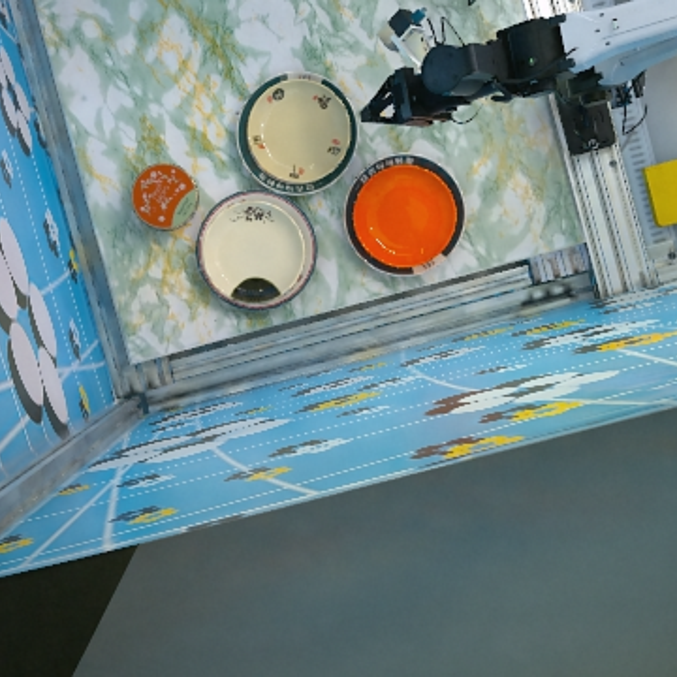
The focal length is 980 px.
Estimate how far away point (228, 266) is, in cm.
145.8
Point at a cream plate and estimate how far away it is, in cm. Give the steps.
Position in the image: (239, 262)
Edges: (253, 201), (253, 304)
Apparent size = 304 - 201 = 103 px
Actual size ~ 15.1 cm
Distance = focal length * actual size / apparent size = 980 * 15.1 / 103 = 143.7 cm
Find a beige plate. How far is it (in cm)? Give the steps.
Position in the image: (296, 141)
Edges: (299, 78), (299, 182)
Apparent size = 182 - 78 = 104 px
Actual size ~ 15.1 cm
Distance = focal length * actual size / apparent size = 980 * 15.1 / 104 = 142.3 cm
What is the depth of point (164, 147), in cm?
146.5
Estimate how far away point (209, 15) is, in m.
1.46
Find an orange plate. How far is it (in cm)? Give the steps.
Position in the image: (388, 230)
Edges: (353, 216), (456, 216)
Apparent size = 456 - 353 = 103 px
Actual size ~ 15.2 cm
Distance = focal length * actual size / apparent size = 980 * 15.2 / 103 = 144.6 cm
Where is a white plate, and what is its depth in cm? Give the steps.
Position in the image: (219, 207)
Edges: (195, 251), (317, 251)
Apparent size = 317 - 195 = 122 px
Actual size ~ 18.0 cm
Distance = focal length * actual size / apparent size = 980 * 18.0 / 122 = 144.6 cm
